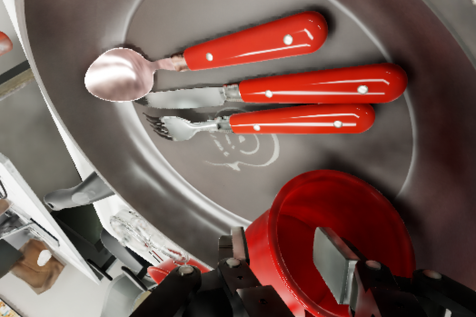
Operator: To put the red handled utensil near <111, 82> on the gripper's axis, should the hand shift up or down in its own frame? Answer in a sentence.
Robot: In the gripper frame, the vertical direction toward the red handled utensil near <111, 82> is up.
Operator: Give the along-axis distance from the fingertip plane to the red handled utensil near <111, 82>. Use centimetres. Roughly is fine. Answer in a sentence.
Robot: Moving straight along its axis, the tool tip reaches the level of the red handled utensil near <111, 82> after 11 cm.
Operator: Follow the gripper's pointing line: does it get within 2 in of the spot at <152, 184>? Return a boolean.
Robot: False
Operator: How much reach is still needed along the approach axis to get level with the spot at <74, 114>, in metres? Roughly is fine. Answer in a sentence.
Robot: Looking down the gripper's axis, the fingertips are behind the spot at <74, 114> by 0.12 m.
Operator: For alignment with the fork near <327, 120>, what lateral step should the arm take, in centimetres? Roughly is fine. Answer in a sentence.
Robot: The side-to-side move that centers the gripper on the fork near <327, 120> is 3 cm to the right.
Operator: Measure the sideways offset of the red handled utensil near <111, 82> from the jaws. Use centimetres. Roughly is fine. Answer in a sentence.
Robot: Measured sideways from the fingers, the position of the red handled utensil near <111, 82> is 12 cm to the left.
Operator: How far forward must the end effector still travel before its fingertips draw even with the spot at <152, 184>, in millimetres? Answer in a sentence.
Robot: The remaining forward travel before the fingers are even with the spot at <152, 184> is 169 mm.
